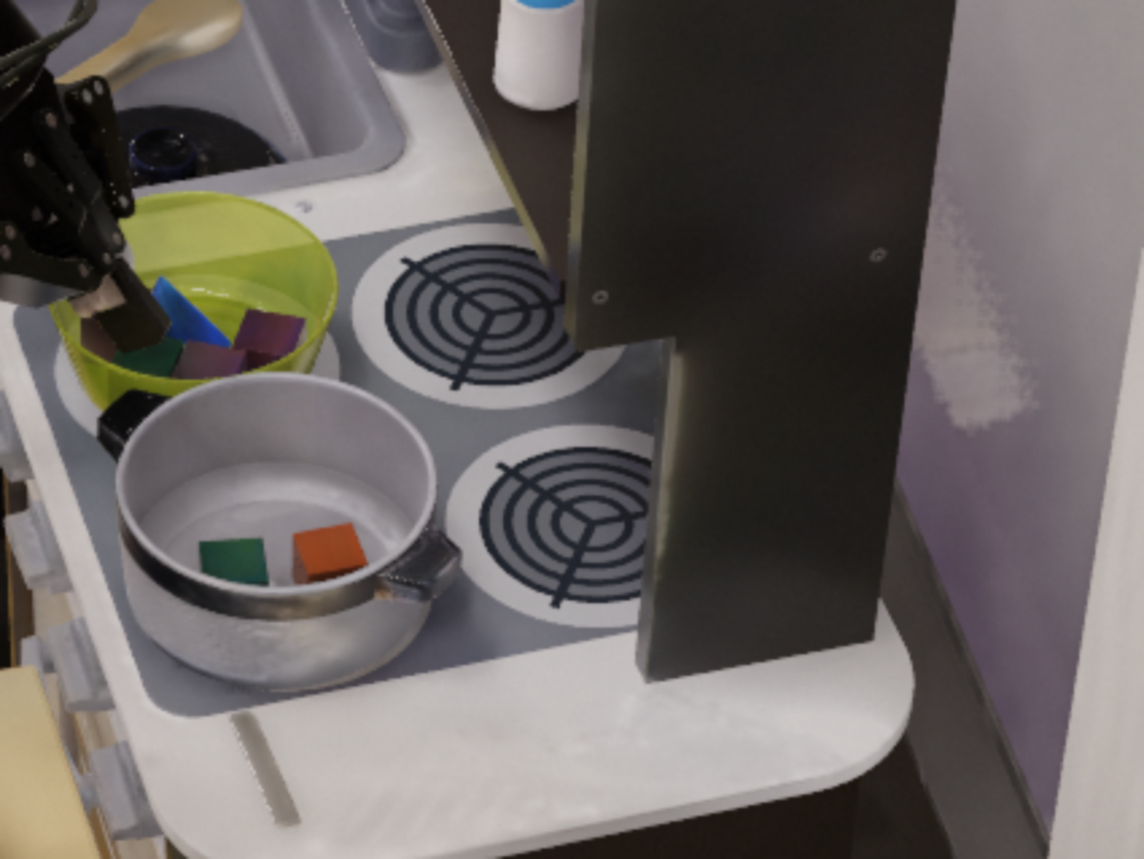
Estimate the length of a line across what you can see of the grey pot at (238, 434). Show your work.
Actual size ≈ 12.4 cm
Edge pixels: (121, 556), (438, 496)
Size in the image = √((438 − 121)² + (556 − 496)²) = 323 px
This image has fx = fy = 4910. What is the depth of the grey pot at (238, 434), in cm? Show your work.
Distance from the camera = focal length × actual size / size in the image = 4910 × 12.4 / 323 = 188.5 cm
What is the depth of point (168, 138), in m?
2.207
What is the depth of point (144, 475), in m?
1.933
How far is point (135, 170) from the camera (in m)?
2.197
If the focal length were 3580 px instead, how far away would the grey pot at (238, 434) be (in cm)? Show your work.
Distance from the camera = focal length × actual size / size in the image = 3580 × 12.4 / 323 = 137.4 cm
